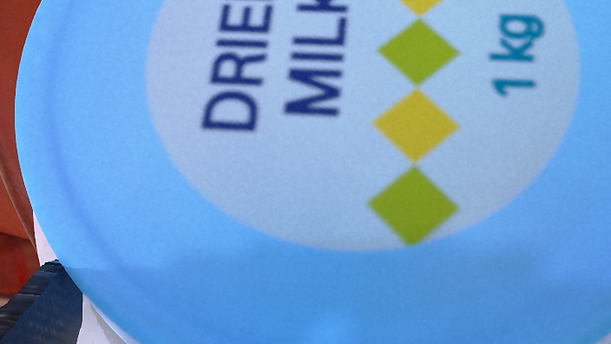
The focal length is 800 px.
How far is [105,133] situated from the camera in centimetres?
12.9

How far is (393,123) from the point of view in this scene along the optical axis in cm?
12.7

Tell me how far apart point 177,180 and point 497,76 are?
0.05 meters

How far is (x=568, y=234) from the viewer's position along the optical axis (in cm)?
11.6

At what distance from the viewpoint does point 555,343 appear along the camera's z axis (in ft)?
0.36

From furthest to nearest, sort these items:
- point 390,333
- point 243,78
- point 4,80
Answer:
1. point 4,80
2. point 243,78
3. point 390,333

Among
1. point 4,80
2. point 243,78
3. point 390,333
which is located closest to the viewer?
point 390,333

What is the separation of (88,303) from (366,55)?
6.3 cm

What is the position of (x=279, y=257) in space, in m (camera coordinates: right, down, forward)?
(-0.004, 0.012, 0.118)

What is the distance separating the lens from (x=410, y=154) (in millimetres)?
124

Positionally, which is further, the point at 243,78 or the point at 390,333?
the point at 243,78

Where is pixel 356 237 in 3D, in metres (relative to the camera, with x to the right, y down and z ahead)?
(0.007, 0.010, 0.118)

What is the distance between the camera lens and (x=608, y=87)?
0.416 feet

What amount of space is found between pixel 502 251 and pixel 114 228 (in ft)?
0.19

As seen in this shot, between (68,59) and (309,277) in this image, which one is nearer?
(309,277)

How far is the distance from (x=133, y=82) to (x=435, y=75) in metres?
0.05

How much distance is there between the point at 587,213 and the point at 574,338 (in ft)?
0.06

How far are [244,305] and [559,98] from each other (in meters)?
0.06

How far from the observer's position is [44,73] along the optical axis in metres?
0.14

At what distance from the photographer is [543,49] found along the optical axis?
131mm

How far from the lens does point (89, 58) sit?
0.14 m

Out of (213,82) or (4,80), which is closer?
(213,82)

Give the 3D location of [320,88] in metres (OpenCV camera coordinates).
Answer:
(0.002, -0.014, 0.131)
